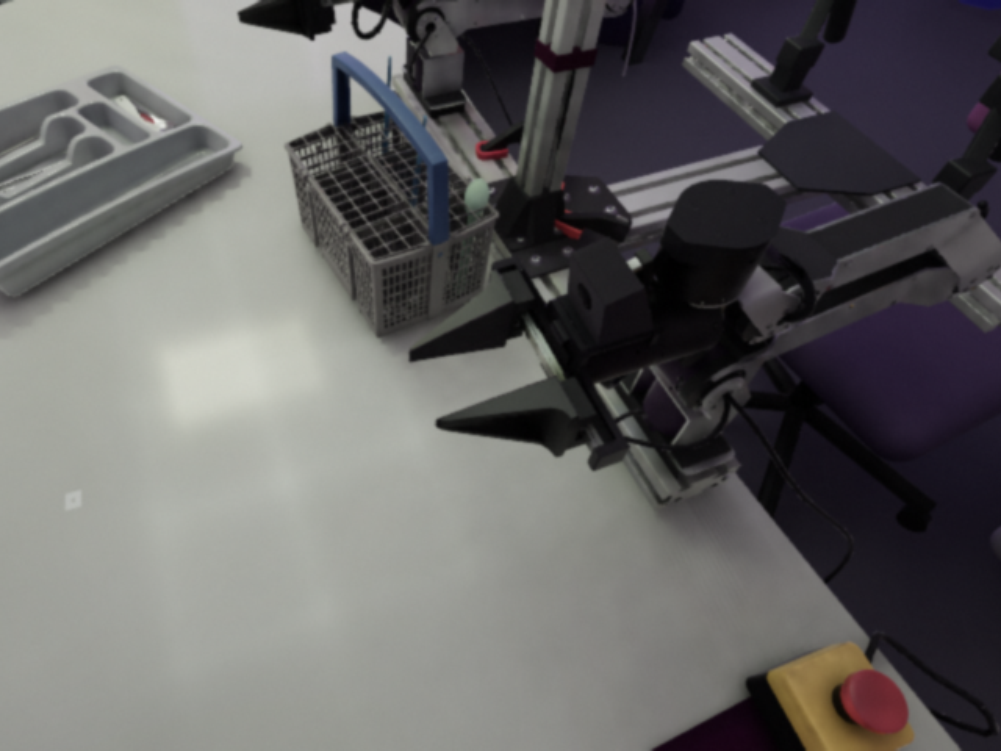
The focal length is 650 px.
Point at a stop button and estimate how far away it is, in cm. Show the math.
Position in the image: (870, 707)
Opposite edges: (772, 734), (894, 682)
Span in pixels = √((894 - 772)² + (734 - 682)²) = 133 px
Real span ≈ 9.7 cm
Distance from the camera = focal length × real span / span in pixels = 650 × 9.7 / 133 = 47.4 cm
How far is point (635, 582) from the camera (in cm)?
57.1
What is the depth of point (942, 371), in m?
1.033
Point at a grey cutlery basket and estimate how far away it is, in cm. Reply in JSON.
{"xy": [363, 258], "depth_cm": 65.3}
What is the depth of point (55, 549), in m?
0.581
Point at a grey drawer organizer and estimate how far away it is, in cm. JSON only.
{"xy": [80, 202], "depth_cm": 81.4}
